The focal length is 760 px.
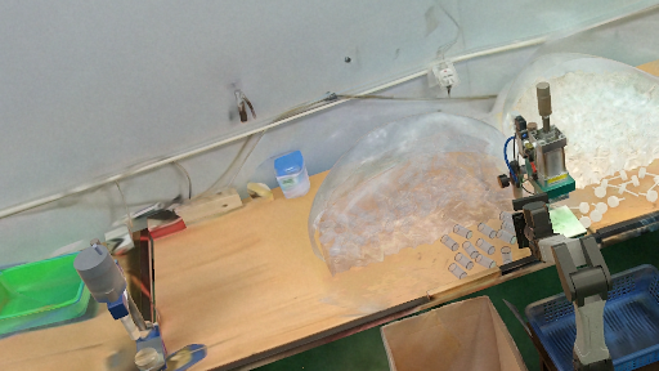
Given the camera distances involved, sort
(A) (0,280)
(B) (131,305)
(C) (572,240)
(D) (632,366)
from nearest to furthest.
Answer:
(C) (572,240) < (D) (632,366) < (B) (131,305) < (A) (0,280)

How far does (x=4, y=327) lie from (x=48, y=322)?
0.472 feet

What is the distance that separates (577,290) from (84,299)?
1619 millimetres

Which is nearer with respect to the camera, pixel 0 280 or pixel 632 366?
pixel 632 366

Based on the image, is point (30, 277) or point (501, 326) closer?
point (501, 326)

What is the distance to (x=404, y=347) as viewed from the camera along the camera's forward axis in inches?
90.12

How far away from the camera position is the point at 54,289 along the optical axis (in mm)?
2631

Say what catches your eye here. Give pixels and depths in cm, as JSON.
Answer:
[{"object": "beige rectangular block", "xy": [201, 206], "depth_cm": 275.1}, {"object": "container", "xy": [283, 171], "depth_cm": 267.4}]

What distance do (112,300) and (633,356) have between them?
1395 mm

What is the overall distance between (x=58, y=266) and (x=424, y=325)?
50.73 inches

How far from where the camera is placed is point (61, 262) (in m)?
2.62

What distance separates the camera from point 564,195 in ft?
7.04

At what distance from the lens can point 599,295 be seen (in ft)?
5.31

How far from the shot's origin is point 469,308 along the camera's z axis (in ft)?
7.35

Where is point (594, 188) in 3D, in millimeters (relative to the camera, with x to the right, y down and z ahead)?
(831, 10, 2373)

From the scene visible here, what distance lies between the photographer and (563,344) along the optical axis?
219.2 centimetres

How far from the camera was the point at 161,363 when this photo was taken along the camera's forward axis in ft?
7.20

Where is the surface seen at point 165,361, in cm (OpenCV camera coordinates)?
(-48.1, 51.5, 221.7)
